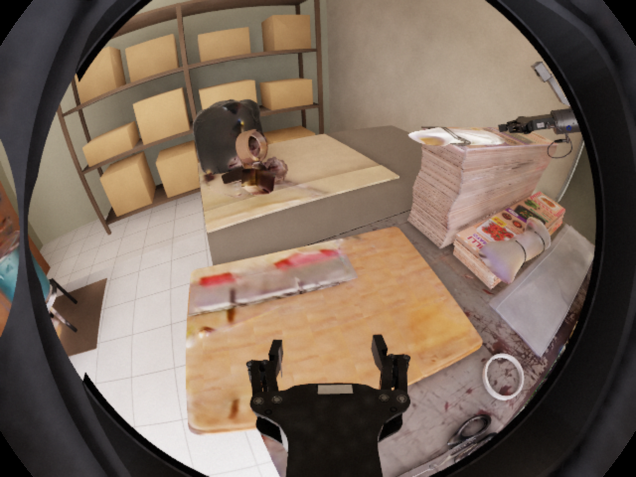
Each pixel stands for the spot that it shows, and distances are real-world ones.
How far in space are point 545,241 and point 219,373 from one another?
28.01 inches

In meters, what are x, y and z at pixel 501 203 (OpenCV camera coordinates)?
(0.515, -0.099, 0.587)

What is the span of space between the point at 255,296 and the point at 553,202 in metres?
0.98

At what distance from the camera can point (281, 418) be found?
0.11m

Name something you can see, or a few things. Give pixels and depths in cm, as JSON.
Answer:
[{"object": "brown ring", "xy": [246, 141], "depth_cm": 68.4}, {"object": "translucent plastic sleeve", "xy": [551, 296], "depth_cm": 38.7}]

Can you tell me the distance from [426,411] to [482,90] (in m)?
1.70

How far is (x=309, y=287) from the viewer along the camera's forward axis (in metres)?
0.47

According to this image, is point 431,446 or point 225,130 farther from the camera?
point 225,130

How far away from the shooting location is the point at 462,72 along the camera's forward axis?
4.045ft

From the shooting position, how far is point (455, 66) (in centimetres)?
125.6

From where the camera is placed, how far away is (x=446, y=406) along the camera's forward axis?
28.9cm

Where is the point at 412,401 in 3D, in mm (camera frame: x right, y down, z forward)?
(139, 239, 304)

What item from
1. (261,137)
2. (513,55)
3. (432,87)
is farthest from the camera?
(432,87)

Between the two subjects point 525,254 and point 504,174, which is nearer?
point 525,254

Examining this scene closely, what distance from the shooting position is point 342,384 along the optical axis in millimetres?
135

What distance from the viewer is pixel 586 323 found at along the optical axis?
8 millimetres

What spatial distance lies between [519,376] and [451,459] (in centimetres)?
19.0

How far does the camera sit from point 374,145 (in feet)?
3.54
